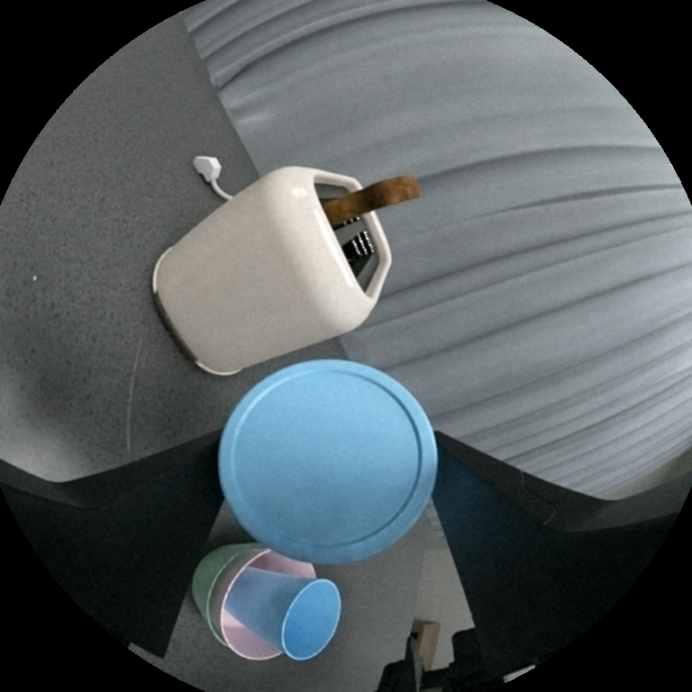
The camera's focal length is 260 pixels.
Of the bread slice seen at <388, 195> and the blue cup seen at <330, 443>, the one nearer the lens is the blue cup.
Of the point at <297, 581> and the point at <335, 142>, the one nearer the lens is the point at <297, 581>.
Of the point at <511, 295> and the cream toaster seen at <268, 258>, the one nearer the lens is the cream toaster seen at <268, 258>.
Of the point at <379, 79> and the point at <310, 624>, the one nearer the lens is the point at <310, 624>.
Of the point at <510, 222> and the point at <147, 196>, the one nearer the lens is the point at <147, 196>.
